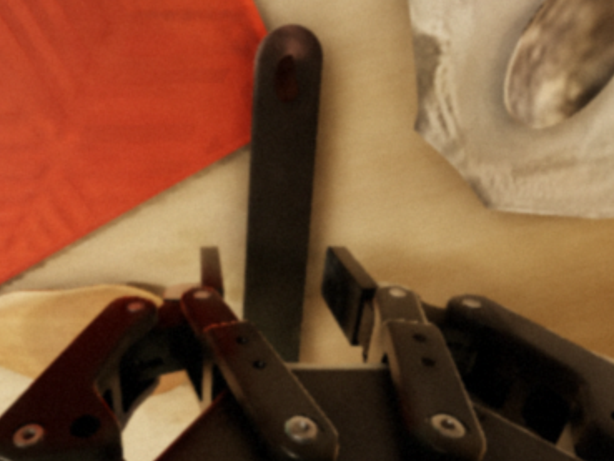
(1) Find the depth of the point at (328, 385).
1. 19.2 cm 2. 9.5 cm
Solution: 2.
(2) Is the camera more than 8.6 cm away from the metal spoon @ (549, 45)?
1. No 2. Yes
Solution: 2.
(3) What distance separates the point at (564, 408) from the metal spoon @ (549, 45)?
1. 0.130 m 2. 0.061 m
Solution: 1.
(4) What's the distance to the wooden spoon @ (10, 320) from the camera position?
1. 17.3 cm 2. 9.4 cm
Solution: 1.
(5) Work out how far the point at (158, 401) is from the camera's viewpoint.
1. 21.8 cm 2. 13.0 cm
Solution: 1.
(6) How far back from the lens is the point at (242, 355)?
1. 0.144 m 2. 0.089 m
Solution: 2.
